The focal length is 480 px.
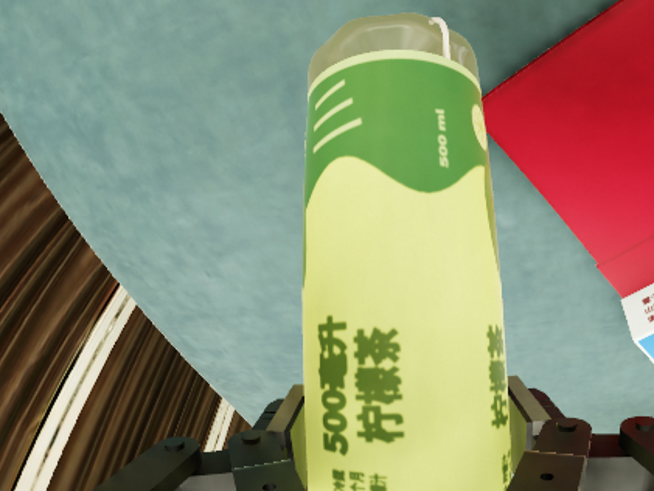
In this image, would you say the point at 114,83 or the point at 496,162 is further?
the point at 114,83

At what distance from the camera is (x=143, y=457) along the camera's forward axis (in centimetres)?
9.9

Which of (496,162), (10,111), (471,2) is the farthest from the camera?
(10,111)

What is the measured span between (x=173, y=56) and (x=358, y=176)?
0.671ft

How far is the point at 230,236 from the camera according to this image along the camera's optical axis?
363 millimetres

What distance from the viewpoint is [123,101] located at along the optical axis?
29.9 centimetres

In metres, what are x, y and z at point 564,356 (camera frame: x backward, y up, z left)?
(-0.376, -0.100, -0.208)

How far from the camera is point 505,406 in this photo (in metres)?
0.116

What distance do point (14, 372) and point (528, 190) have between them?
0.828 m

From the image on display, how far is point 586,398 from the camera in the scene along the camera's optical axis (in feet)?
1.364

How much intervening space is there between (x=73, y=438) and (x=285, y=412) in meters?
0.836

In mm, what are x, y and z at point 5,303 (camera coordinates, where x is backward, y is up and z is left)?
(-717, -100, 578)

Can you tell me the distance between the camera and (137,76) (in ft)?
0.929

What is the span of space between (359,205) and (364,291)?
0.071 ft

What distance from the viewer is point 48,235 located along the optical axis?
0.829 meters

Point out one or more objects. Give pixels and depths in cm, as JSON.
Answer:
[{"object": "bottle", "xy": [429, 314], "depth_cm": 10.9}]

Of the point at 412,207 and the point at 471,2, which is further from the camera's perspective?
the point at 471,2

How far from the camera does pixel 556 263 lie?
30.8 cm
